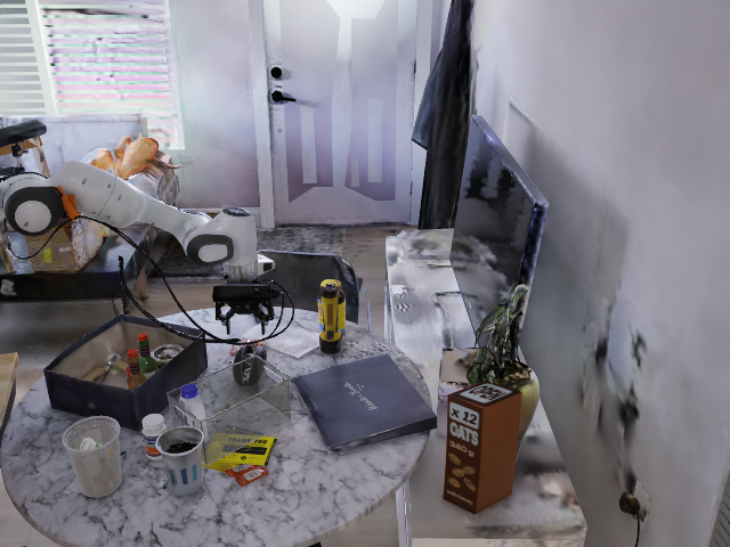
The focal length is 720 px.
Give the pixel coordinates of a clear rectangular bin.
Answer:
[233, 413]

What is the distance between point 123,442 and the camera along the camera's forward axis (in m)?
1.707

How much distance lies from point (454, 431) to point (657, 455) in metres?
0.471

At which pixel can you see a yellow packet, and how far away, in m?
[265, 443], 1.701 m

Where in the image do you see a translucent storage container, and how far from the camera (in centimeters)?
[96,475], 151.1 centimeters

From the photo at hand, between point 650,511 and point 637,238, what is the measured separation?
2.109 ft

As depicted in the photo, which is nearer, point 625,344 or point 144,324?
point 625,344

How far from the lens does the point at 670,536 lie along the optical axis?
1605mm

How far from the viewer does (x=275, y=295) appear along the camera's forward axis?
69.46 inches

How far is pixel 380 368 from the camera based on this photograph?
194.3 centimetres

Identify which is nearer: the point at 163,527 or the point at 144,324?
the point at 163,527

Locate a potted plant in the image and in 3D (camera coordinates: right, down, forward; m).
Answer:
[528,381], at (0.398, 0.262, 1.761)

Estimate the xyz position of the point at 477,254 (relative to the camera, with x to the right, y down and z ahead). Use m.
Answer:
(0.372, -0.062, 2.398)

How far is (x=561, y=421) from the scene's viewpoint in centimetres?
232.9

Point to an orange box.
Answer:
[496, 423]

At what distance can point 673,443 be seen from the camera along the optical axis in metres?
1.579

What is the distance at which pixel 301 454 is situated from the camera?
1.672 metres

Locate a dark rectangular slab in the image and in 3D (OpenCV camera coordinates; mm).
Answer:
(370, 415), at (12, 345, 1762)

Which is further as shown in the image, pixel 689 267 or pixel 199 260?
pixel 199 260

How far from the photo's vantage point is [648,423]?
1701 mm

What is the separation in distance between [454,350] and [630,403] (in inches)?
20.16

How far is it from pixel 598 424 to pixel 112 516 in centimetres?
128.4

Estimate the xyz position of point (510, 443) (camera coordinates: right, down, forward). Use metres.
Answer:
(0.334, 0.392, 1.665)
